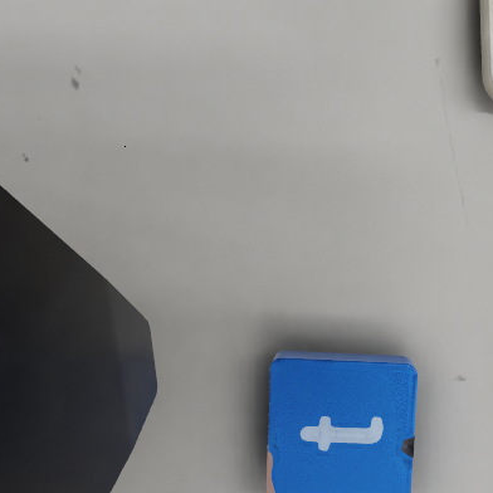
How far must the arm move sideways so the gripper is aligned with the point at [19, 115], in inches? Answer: About 2.8 in to the left.
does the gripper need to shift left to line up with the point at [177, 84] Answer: Yes.
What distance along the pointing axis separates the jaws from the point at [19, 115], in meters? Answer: Roughly 0.067 m ahead of the tips.
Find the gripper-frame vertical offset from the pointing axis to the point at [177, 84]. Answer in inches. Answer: Shift 1.1 in up.
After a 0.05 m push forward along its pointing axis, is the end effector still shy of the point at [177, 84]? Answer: Yes.
